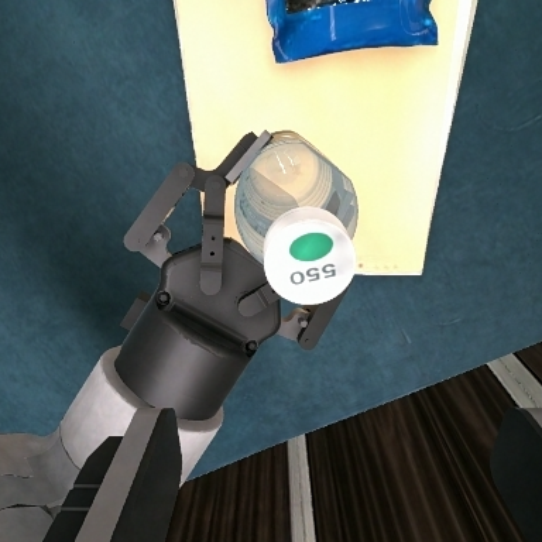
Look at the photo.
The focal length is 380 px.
How far is the spot at (x=466, y=285) laterally from where the fingertips are? Report lengths in inches.
right by 7.1
Shift the hand to face the spot at (x=164, y=153): how much over and up or down? Report lengths in inches.
left by 4.5, then up by 0.9
How far is the spot at (x=483, y=215) from my fingertips? Report lengths in inches.
13.4
How far in front of the tool tip does the spot at (x=466, y=285) sit along the gripper's axis, ignoring sideways offset? Report lengths in inches.
11.2
